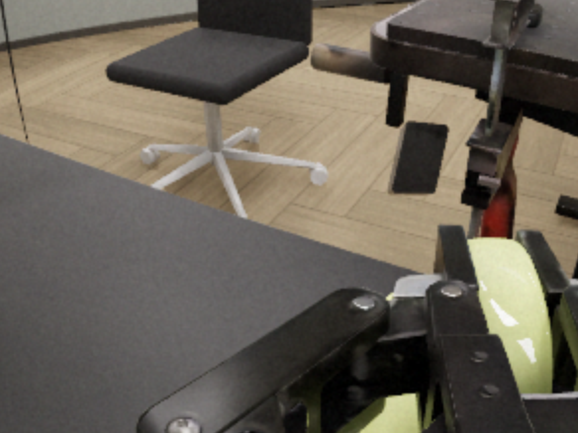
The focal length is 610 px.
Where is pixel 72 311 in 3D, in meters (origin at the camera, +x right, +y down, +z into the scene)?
(-0.135, 0.059, 0.362)

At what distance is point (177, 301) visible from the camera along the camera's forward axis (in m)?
0.368

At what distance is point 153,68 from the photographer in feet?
5.364

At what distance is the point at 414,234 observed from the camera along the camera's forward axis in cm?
172.7

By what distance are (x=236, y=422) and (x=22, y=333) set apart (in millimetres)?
302

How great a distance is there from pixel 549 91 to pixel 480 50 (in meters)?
0.050

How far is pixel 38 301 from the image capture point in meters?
0.369

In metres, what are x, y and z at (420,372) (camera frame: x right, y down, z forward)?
(0.027, 0.033, 0.121)

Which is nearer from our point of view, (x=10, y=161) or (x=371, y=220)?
(x=10, y=161)

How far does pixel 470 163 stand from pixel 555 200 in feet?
5.447

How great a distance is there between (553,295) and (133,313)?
0.924 feet

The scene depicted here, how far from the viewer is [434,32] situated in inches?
14.16

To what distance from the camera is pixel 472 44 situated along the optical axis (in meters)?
0.350

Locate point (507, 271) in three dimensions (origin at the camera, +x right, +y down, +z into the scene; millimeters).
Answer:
(51, 13, 136)

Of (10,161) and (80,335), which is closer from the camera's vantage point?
(80,335)

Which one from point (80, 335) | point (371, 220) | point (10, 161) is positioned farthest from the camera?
point (371, 220)

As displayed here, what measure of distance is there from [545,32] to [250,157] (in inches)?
62.49

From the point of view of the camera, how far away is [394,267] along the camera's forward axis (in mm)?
387

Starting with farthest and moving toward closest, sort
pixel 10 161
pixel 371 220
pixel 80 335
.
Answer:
1. pixel 371 220
2. pixel 10 161
3. pixel 80 335

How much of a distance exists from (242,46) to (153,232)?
4.706 feet

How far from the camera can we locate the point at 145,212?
45.4 cm

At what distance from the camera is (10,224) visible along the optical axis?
1.460ft
